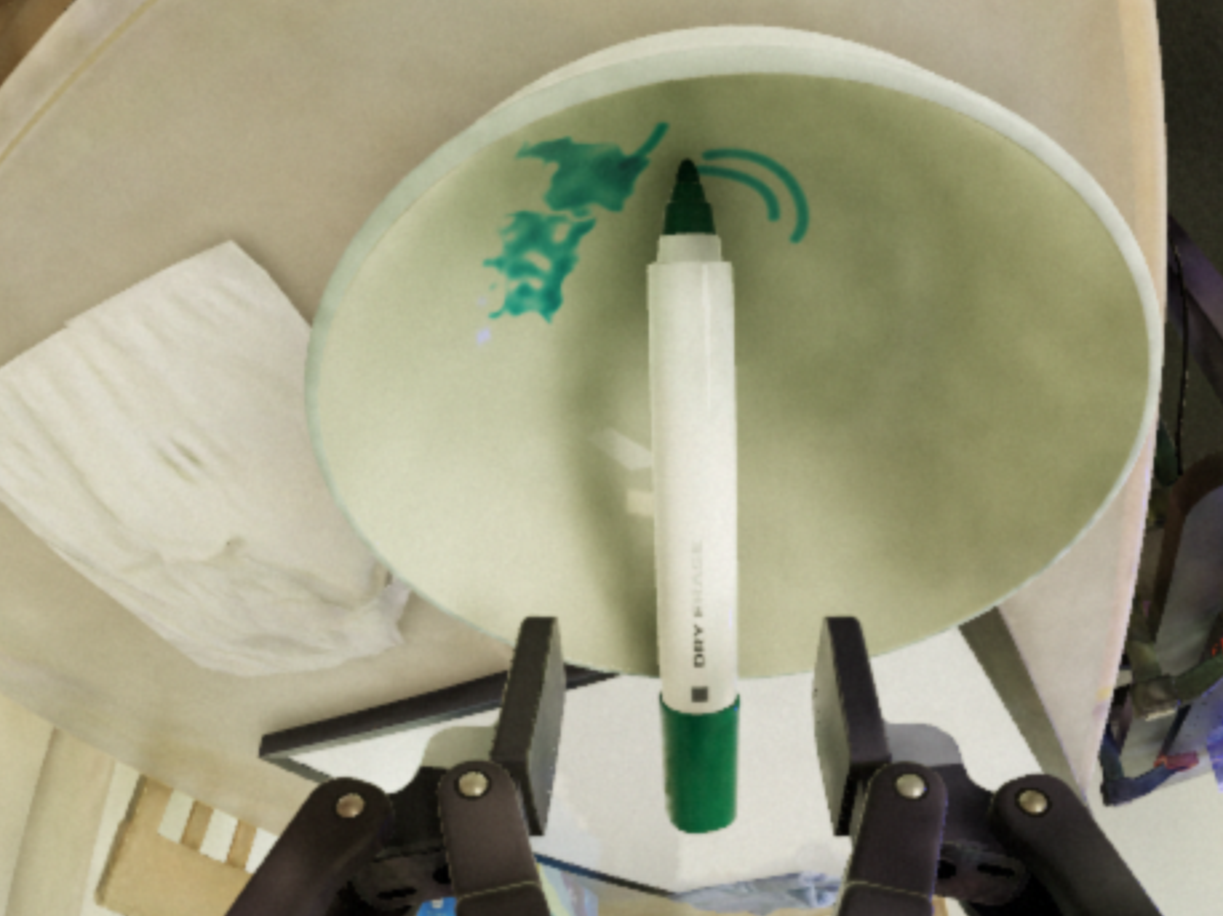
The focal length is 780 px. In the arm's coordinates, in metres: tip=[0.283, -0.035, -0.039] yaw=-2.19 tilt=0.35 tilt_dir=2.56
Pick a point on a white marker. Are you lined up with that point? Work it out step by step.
White marker: at (684, 586)
Going straight down, the gripper lands at: (686, 580)
Error right in the picture ≈ 0.000 m
Error up in the picture ≈ -0.001 m
Picture right, in the arm's axes = (cos(yaw), sin(yaw)) = (cos(-2.19), sin(-2.19)) = (-0.580, -0.814)
Picture up, in the arm's axes = (-sin(yaw), cos(yaw)) = (0.814, -0.580)
Move = error right × picture right + error up × picture up = 0.000 × (-0.580, -0.814) + (-0.001) × (0.814, -0.580) = (-0.001, 0.001) m
New position = tip + move = (0.283, -0.035) + (-0.001, 0.001) = (0.282, -0.034) m
Distance to move = √((-0.001)² + 0.001²) = 0.001 m
Lined up (within 0.02 m)? 0.001 < 0.02, so yes
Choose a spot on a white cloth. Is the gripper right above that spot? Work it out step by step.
White cloth: at (198, 546)
Going straight down, the gripper lands at: (686, 580)
Error right in the picture ≈ -0.182 m
Error up in the picture ≈ -0.073 m, ignoring height (the point only appears above the landing spot because of the viewpoint)
Picture right, in the arm's axes = (cos(yaw), sin(yaw)) = (cos(-2.19), sin(-2.19)) = (-0.580, -0.814)
Picture up, in the arm's axes = (-sin(yaw), cos(yaw)) = (0.814, -0.580)
Move = error right × picture right + error up × picture up = -0.182 × (-0.580, -0.814) + (-0.073) × (0.814, -0.580) = (0.046, 0.190) m
New position = tip + move = (0.283, -0.035) + (0.046, 0.190) = (0.329, 0.155) m
Distance to move = √(0.046² + 0.190²) = 0.195 m
Lined up (within 0.02 m)? 0.195 ≥ 0.02, so no
